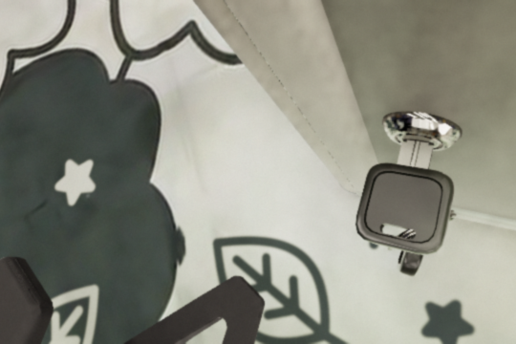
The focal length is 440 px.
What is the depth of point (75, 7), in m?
0.37
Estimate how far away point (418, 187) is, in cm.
11.2
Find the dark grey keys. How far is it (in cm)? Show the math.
Pixel: (403, 193)
Opposite edges: (371, 167), (445, 238)
Span in pixels = sqrt((445 - 371)^2 + (238 - 167)^2) = 103 px
Physical span ≈ 2.5 cm
Depth = focal length * physical span / span in pixels = 440 * 2.5 / 103 = 10.7 cm
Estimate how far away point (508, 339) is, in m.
0.22
